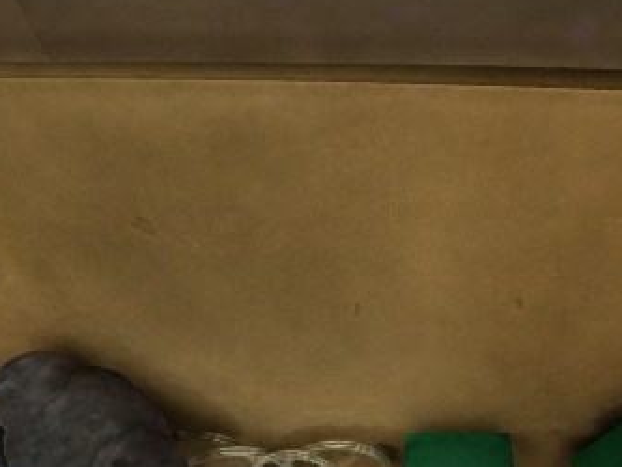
viewer distance to the metal rings at (303, 451) (cm)	12.5
viewer distance to pixel (594, 81) (cm)	5.9
viewer distance to pixel (88, 150) (cm)	9.5
viewer distance to pixel (230, 141) (cm)	8.4
viewer distance to pixel (583, 4) (cm)	6.0
viewer distance to pixel (499, 234) (cm)	7.7
